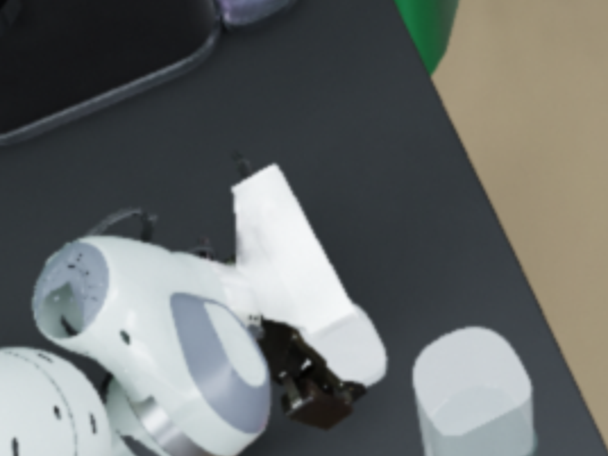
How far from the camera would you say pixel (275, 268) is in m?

Estimated at 1.82 meters.

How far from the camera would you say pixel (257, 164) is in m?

Estimated at 2.18 meters.

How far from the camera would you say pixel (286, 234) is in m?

Estimated at 1.83 meters.

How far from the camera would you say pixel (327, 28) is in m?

Estimated at 2.23 meters.

